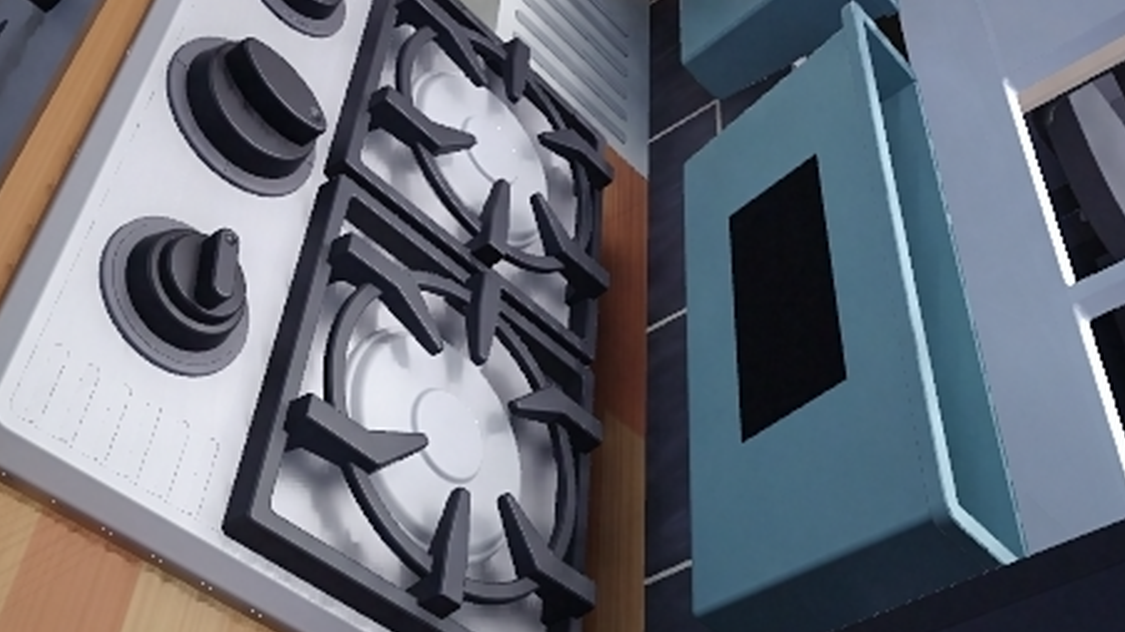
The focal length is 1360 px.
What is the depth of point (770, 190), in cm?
54.7
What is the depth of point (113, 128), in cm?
39.6
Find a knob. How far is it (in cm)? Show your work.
Position in the image: (187, 309)
Edge pixels: (183, 229), (188, 350)
Size in pixels = √((188 - 183)² + (350 - 229)²) = 121 px
Actual size ≈ 3.3 cm
Depth = focal length · actual size / size in pixels = 1360 · 3.3 / 121 = 37.1 cm
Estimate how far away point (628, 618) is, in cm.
49.9
